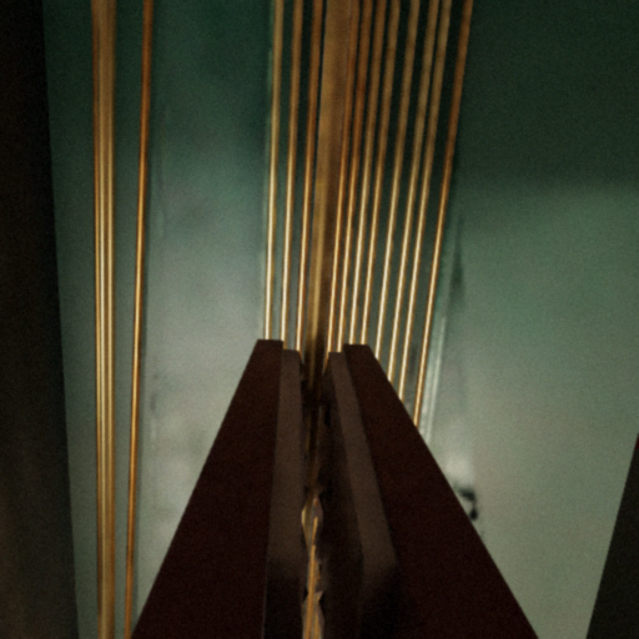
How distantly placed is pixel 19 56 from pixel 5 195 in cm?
3.3

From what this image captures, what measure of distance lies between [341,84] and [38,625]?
174 mm

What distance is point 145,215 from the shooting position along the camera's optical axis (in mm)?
147

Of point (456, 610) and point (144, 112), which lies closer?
point (456, 610)

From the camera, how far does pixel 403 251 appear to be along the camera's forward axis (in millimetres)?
153

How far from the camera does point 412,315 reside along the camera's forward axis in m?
0.158

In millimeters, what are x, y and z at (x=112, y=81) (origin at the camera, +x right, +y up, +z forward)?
(-54, 62, 137)

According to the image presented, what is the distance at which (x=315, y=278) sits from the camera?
62 millimetres

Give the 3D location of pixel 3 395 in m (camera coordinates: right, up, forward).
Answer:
(-0.077, -0.018, 0.127)

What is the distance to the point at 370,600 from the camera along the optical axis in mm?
31

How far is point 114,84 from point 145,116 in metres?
0.011

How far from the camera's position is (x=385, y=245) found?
15.3 centimetres

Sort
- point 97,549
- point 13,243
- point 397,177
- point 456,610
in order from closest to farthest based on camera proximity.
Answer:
point 456,610, point 13,243, point 397,177, point 97,549

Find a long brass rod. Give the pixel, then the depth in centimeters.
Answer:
(102, 9), 13.1 centimeters

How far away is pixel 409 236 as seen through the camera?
0.499ft

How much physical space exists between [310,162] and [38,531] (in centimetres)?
13.0

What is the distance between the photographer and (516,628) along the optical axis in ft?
0.088

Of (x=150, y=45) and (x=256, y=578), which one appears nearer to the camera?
(x=256, y=578)
